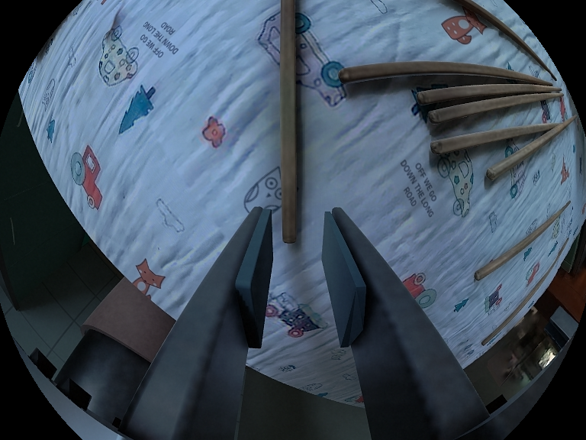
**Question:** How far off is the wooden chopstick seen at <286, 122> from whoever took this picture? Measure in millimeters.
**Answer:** Around 80 mm

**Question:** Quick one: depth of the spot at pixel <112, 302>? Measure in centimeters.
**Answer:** Around 17.1 cm

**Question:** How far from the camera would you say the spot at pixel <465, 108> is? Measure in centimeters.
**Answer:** Around 7.3 cm

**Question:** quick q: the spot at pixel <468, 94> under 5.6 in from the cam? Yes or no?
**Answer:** Yes

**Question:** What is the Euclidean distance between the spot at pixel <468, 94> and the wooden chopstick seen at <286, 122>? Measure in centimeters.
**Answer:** Around 10.2 cm

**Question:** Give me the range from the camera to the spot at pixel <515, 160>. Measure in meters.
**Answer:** Around 0.079 m

